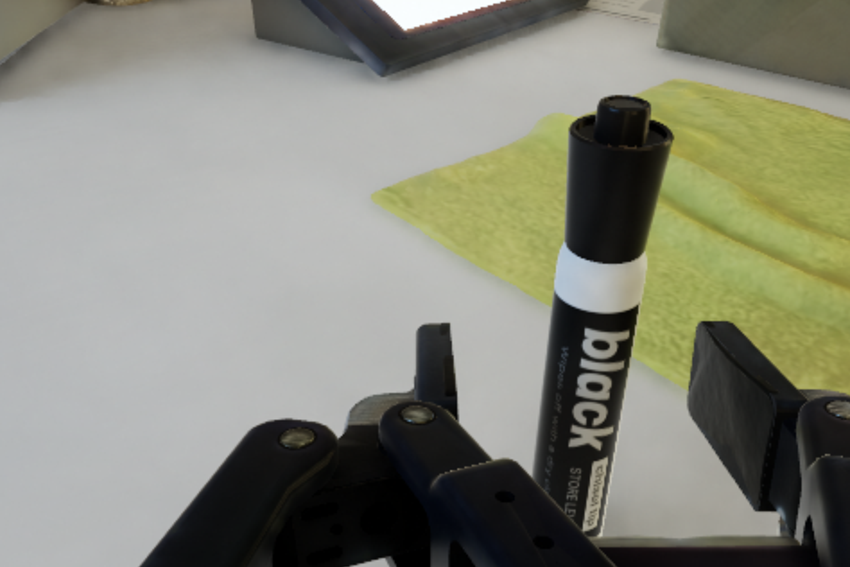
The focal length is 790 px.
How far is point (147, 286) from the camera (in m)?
0.316
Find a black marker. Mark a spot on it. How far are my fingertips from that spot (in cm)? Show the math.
Where the fingertips would meet: pixel (568, 357), depth ~ 17.1 cm
Black marker: pixel (601, 331), depth ~ 15.3 cm
Forward = object depth - fingertip depth = 15.3 - 17.1 = -1.8 cm
Right of the fingertips ~ 0.3 cm
Down from the fingertips ~ -0.6 cm
Total distance = sqrt(forward**2 + right**2 + down**2) = sqrt((-1.8)**2 + 0.3**2 + (-0.6)**2) = 1.9 cm
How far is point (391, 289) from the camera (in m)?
0.315
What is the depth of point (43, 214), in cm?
37.0
